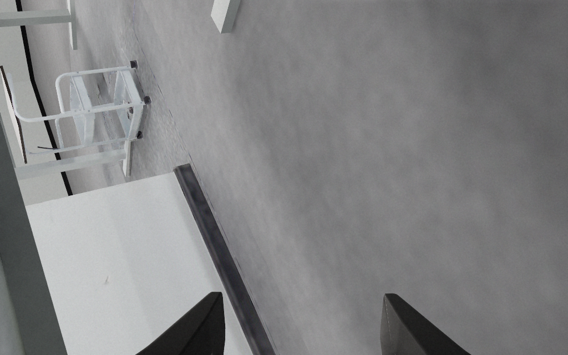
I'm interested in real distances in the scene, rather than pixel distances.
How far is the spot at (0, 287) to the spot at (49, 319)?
I'd say 98 mm.
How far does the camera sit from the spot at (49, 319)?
That's 537 mm.
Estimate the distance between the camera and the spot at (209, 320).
94 mm from the camera.
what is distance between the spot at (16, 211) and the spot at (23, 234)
34 mm or so.
